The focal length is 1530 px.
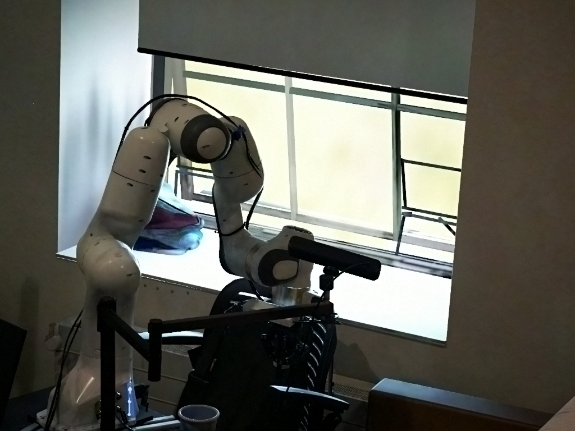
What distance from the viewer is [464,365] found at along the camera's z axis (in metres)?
3.91

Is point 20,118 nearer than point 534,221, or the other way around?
point 534,221

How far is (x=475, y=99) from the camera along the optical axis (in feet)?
12.27

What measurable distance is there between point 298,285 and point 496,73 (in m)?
0.74

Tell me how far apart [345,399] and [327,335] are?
316 millimetres

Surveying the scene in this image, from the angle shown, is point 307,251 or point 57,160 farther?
point 57,160

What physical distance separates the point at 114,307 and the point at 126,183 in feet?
1.15

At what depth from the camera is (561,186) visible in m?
3.68

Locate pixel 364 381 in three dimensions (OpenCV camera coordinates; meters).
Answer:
(0.205, 0.440, 4.060)

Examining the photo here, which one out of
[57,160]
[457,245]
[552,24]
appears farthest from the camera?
[57,160]

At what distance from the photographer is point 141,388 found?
3514mm

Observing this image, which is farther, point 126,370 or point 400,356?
point 400,356

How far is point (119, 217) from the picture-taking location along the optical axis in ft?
10.31

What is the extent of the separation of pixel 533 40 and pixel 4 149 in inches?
64.89

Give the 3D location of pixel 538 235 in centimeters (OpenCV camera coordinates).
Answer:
(61.4, 5.0, 374.0)

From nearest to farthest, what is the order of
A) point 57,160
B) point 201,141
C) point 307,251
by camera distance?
1. point 307,251
2. point 201,141
3. point 57,160

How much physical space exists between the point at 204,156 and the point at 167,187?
1610 mm

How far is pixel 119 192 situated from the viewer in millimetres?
3131

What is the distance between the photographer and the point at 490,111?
146.79 inches

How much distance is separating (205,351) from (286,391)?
112.0 centimetres

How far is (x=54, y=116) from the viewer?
4347 mm

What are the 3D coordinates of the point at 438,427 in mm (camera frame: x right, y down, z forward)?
(368, 517, 3730)

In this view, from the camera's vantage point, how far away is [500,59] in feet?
12.10
